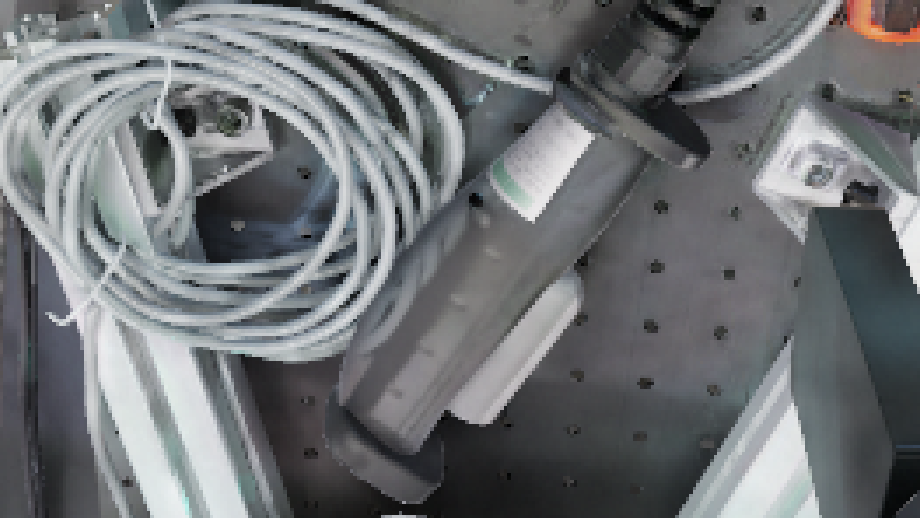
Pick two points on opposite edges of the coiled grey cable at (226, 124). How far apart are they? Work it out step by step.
Physical size ≈ 12.1 cm
Edge pixels: (190, 346), (247, 3)
Apparent size = √((247 - 190)² + (346 - 3)²) = 348 px
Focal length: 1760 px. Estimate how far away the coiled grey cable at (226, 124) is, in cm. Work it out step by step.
Depth = focal length × physical size / apparent size = 1760 × 12.1 / 348 = 61.2 cm
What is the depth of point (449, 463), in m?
0.675
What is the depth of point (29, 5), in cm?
61.6
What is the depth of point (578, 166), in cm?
56.4
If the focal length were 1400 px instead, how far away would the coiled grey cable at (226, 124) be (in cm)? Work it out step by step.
Depth = focal length × physical size / apparent size = 1400 × 12.1 / 348 = 48.7 cm
